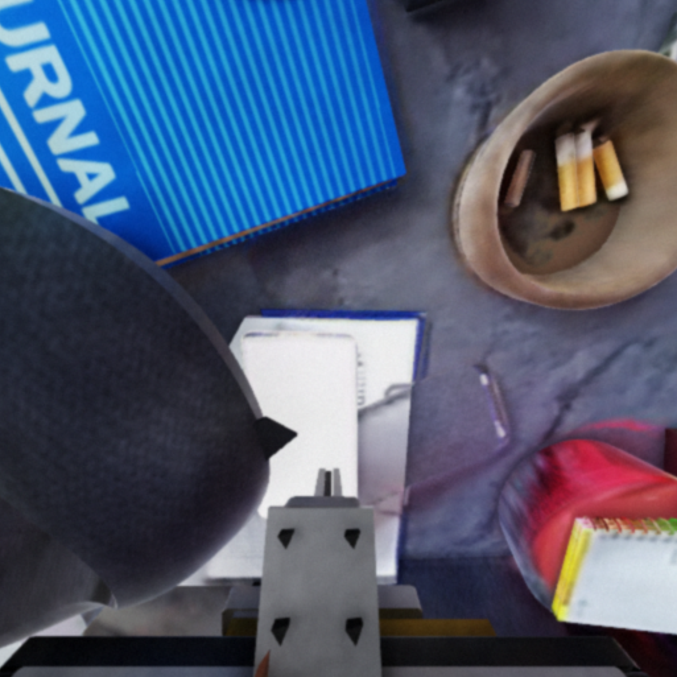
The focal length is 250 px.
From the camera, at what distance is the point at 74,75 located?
0.101 metres

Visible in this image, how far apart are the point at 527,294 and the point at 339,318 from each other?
10.6 centimetres

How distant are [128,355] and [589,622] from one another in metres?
0.321

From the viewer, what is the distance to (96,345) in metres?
0.090

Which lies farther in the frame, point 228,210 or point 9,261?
point 228,210

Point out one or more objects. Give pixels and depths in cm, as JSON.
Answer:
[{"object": "brown ashtray", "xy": [663, 209], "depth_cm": 12.6}, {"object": "red round container", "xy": [515, 504], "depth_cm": 20.0}]

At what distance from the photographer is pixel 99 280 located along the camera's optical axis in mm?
88

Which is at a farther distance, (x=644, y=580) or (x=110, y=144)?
(x=644, y=580)

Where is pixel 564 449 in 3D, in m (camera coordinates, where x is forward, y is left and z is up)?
(0.196, -0.170, -0.080)

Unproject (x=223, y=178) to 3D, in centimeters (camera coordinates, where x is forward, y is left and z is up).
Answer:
(11.9, 5.9, 8.5)

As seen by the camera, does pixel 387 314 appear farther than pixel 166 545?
Yes

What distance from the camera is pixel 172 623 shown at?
25.3 cm

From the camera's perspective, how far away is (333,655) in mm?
60

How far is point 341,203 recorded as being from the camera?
0.479 ft

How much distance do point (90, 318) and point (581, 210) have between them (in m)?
0.252

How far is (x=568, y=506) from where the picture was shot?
169 mm

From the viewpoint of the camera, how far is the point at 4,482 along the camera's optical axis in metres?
0.092

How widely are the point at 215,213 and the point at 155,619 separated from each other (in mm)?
365
